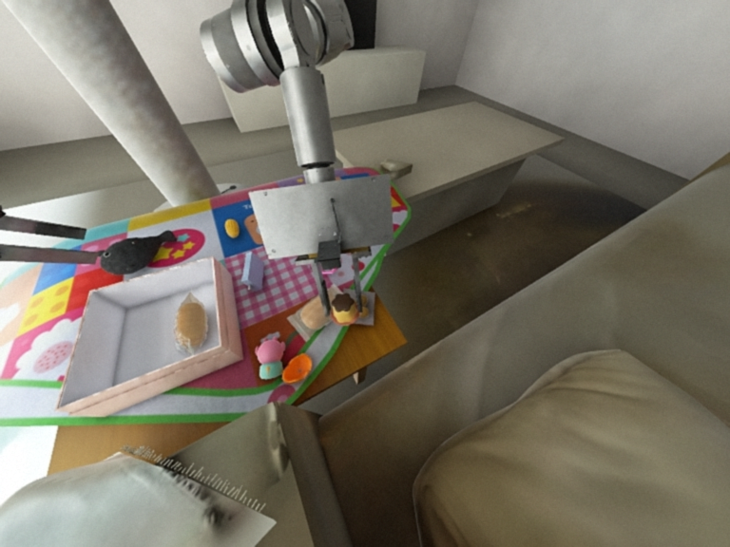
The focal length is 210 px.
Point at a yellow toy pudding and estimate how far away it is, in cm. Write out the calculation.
Position in the image: (343, 302)
Edge pixels: (345, 293), (345, 325)
Size in the image = 325 − 293 = 32 px
Real size ≈ 5.1 cm
Distance from the camera = focal length × real size ÷ size in the image = 210 × 5.1 ÷ 32 = 33.5 cm
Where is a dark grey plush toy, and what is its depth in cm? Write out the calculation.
Position in the image: (128, 258)
Edge pixels: (133, 237), (143, 267)
Size in the image = √((143 − 133)² + (267 − 237)²) = 32 px
Real size ≈ 6.6 cm
Distance from the camera = focal length × real size ÷ size in the image = 210 × 6.6 ÷ 32 = 43.3 cm
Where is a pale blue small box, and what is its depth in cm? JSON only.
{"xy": [256, 271], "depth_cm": 44.0}
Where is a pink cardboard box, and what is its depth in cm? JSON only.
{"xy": [101, 384], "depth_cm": 31.7}
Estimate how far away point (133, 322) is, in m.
0.390
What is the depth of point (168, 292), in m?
0.418
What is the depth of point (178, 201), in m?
0.711
